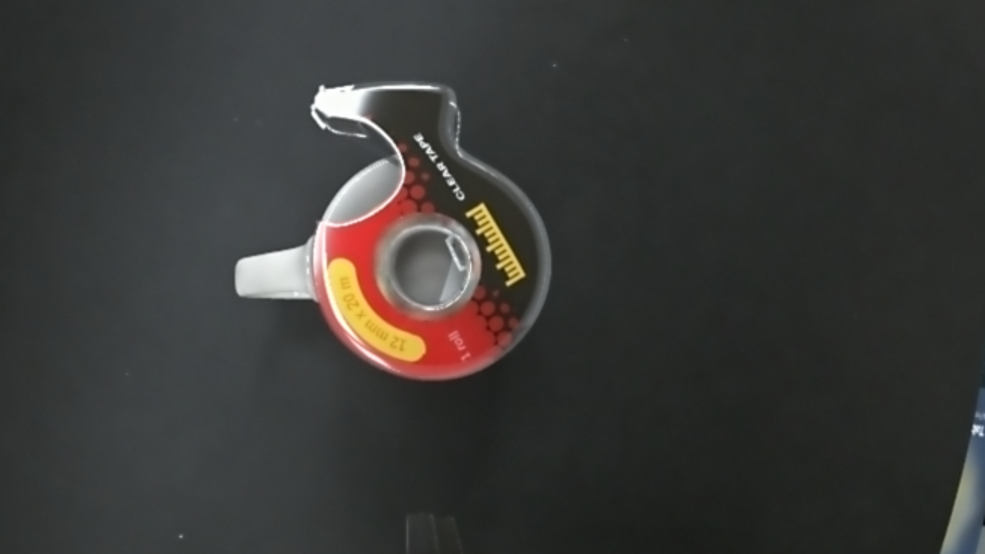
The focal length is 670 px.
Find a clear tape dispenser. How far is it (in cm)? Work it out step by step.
Location: (461, 345)
Opposite edges: (430, 83), (430, 380)
Size in pixels = 380 - 83 = 297 px
Physical size ≈ 8.6 cm
Depth = focal length × physical size / size in pixels = 670 × 8.6 / 297 = 19.4 cm
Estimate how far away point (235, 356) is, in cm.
32.8
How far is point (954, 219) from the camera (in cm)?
33.0
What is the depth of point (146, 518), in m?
0.32
